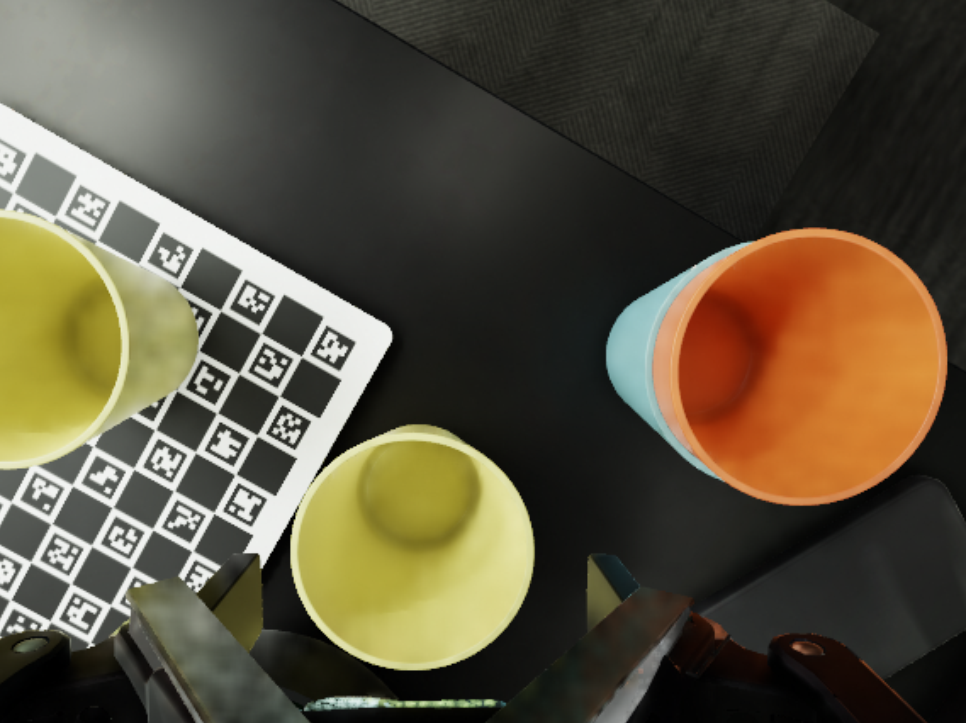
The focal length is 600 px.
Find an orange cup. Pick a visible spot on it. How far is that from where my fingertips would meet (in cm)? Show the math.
Where the fingertips would meet: pixel (424, 569), depth ≈ 17.0 cm
Orange cup: pixel (778, 362), depth ≈ 23.3 cm
Forward = object depth - fingertip depth = 23.3 - 17.0 = 6.3 cm
Right of the fingertips ≈ 13.5 cm
Down from the fingertips ≈ -6.0 cm
Straight-line distance = sqrt(forward^2 + right^2 + down^2) = sqrt(6.3^2 + 13.5^2 + (-6.0)^2) = 16.1 cm
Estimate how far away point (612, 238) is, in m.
0.265
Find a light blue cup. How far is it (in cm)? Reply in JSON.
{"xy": [637, 374], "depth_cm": 20.0}
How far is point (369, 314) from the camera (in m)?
0.265
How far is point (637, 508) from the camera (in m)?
0.274
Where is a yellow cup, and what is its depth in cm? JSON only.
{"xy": [399, 523], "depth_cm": 27.1}
